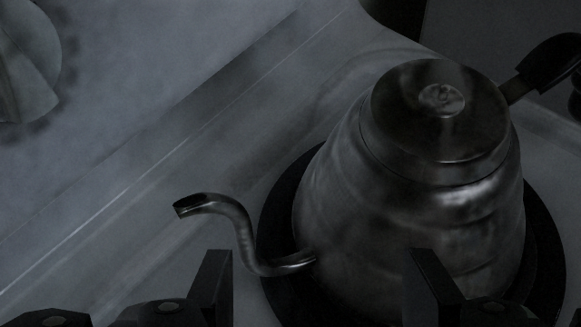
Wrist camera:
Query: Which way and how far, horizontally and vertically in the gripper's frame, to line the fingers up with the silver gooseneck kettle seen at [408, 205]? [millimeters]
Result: Right 49 mm and down 12 mm.
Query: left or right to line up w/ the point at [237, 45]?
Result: Left.
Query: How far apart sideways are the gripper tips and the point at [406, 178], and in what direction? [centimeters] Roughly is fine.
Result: Right 5 cm.
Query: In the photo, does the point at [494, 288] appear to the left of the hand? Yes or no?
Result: No.
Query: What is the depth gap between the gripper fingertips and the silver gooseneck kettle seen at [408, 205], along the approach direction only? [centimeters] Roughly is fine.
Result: 13 cm.
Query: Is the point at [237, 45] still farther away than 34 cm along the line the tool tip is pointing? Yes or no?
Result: No.
